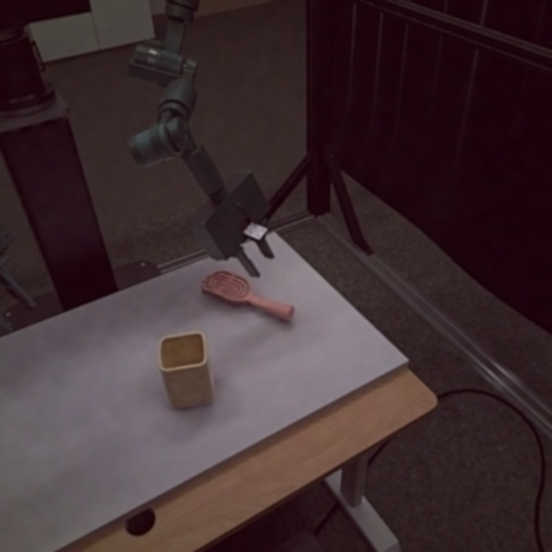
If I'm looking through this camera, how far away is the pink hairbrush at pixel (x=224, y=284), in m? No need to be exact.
1.2
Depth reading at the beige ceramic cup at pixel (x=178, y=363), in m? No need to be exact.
1.0
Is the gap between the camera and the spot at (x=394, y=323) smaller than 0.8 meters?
no
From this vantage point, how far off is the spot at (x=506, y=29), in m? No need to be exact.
1.8
